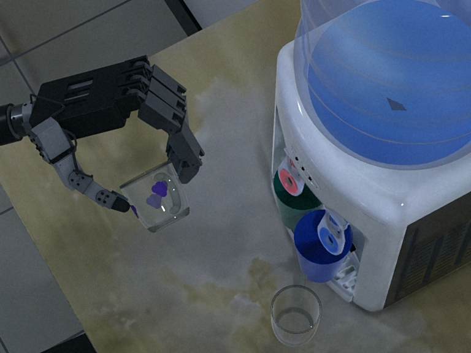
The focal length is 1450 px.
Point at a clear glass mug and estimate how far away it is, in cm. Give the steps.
Position in the image: (168, 194)
Endpoints: (144, 172), (171, 223)
Size in pixels = √((171 - 144)² + (223 - 172)²) = 58 px
Actual size ≈ 7.3 cm
Depth = focal length · actual size / size in pixels = 1450 · 7.3 / 58 = 182.5 cm
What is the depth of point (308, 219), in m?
1.98
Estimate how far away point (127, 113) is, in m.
1.79
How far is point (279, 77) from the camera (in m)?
1.81
